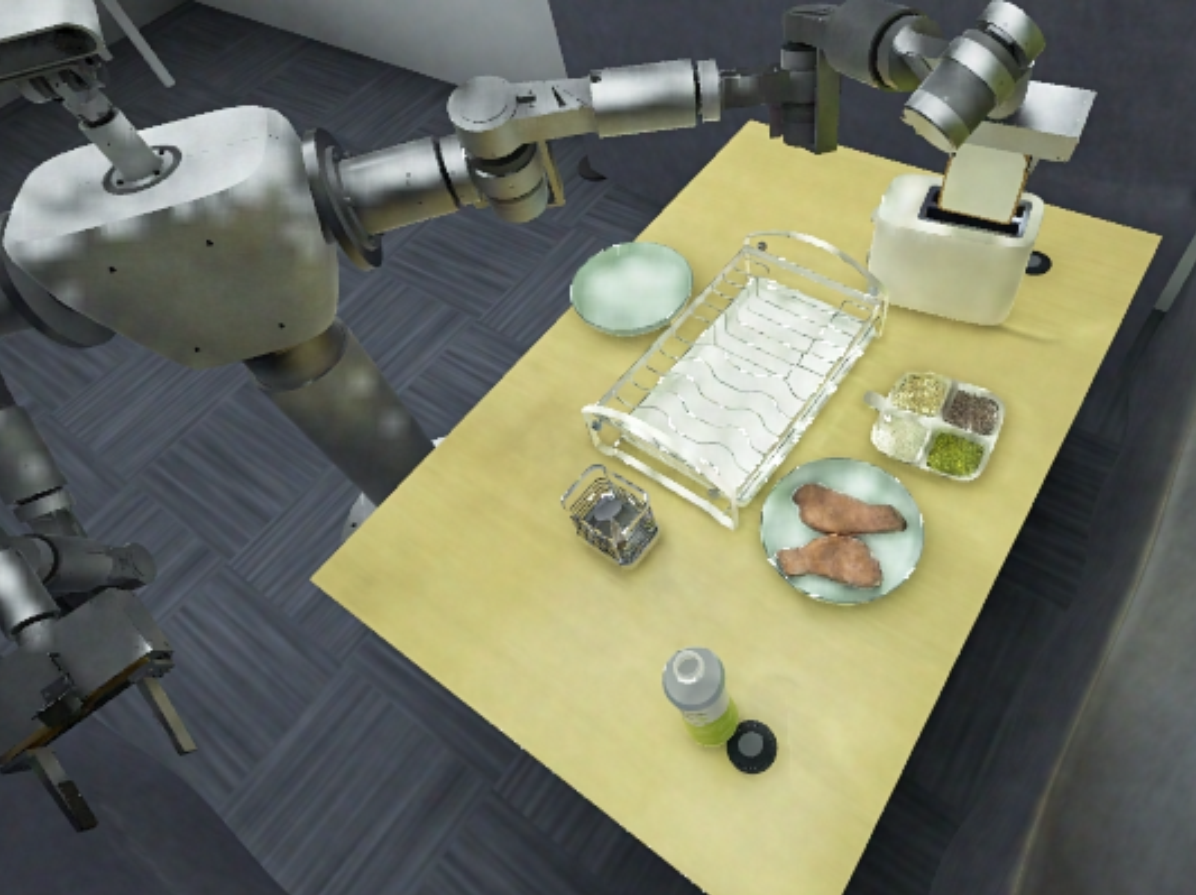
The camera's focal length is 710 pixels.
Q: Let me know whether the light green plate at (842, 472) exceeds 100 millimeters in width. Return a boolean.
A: True
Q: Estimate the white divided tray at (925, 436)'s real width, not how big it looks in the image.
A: Roughly 184 millimeters
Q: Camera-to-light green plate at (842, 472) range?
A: Roughly 988 millimeters
